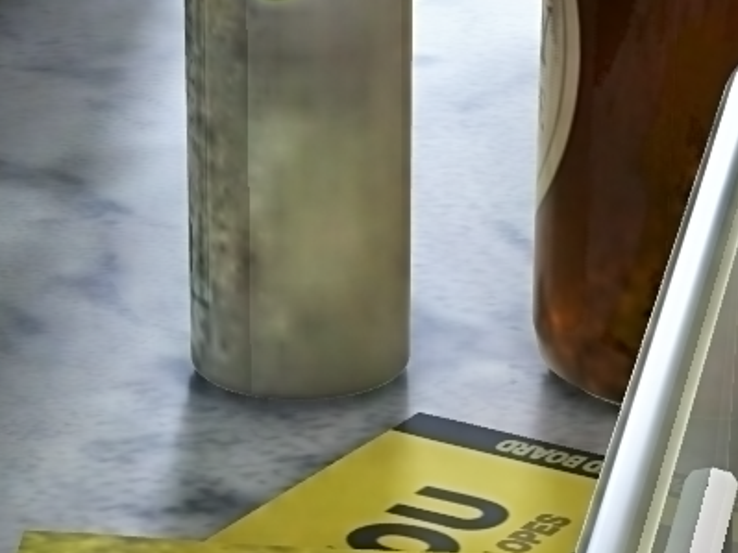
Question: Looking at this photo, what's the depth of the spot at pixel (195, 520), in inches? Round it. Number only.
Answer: 22

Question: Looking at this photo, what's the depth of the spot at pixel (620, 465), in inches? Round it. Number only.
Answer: 9

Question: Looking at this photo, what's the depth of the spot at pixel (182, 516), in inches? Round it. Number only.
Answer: 22

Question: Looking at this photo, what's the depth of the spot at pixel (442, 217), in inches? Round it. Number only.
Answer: 26

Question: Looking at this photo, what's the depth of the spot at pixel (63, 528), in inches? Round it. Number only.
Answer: 22

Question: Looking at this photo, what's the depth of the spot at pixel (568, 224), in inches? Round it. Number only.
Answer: 23

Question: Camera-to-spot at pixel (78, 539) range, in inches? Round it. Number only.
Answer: 21

